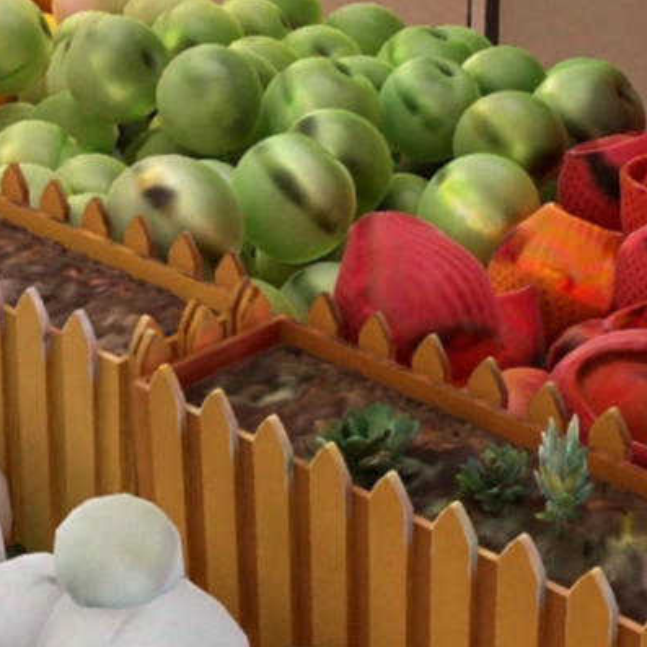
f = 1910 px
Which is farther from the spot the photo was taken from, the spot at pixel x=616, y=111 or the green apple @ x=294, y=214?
The spot at pixel x=616, y=111.

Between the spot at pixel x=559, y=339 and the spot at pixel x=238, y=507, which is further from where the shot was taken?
The spot at pixel x=559, y=339.

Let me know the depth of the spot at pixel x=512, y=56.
Approx. 55.1 inches.

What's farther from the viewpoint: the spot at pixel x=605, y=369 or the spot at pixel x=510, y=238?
The spot at pixel x=510, y=238.

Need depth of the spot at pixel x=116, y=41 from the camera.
Approx. 52.7 inches.

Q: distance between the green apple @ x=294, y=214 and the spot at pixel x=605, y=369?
Approx. 11.3 inches.

